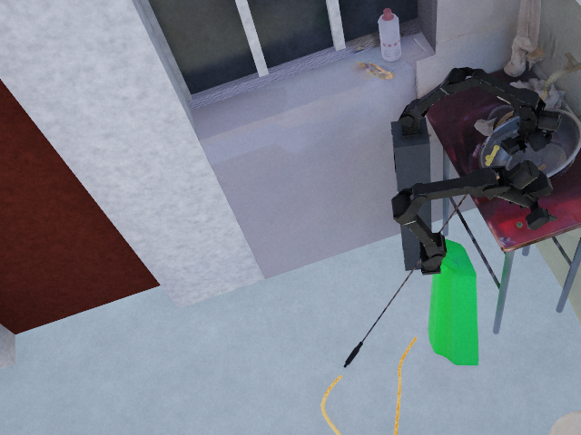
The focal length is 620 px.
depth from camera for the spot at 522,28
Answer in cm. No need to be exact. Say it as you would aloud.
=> two hundred twenty-two centimetres
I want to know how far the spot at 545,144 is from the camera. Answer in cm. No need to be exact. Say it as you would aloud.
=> two hundred ten centimetres
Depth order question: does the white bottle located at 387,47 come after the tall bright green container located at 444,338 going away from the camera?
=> no
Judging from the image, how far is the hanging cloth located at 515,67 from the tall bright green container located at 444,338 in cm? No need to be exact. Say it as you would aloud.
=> one hundred twenty-two centimetres
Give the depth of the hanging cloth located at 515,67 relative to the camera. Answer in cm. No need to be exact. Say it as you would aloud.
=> two hundred forty-four centimetres
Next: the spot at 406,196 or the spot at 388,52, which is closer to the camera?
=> the spot at 406,196
